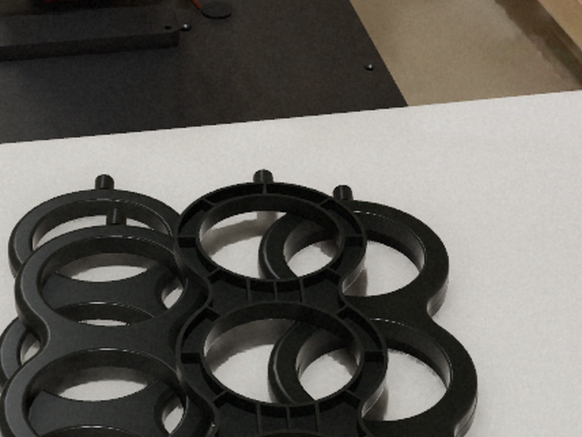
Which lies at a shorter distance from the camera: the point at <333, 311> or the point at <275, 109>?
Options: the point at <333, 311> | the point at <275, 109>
the point at <333, 311>
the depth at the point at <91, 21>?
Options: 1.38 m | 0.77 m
1.38 m
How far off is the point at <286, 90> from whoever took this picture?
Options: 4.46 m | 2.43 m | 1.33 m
1.33 m
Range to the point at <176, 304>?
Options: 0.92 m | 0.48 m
0.48 m
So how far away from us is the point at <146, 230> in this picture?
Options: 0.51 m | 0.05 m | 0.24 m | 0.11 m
0.51 m
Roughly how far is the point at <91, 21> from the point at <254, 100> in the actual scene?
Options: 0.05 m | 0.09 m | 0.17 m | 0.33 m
0.17 m
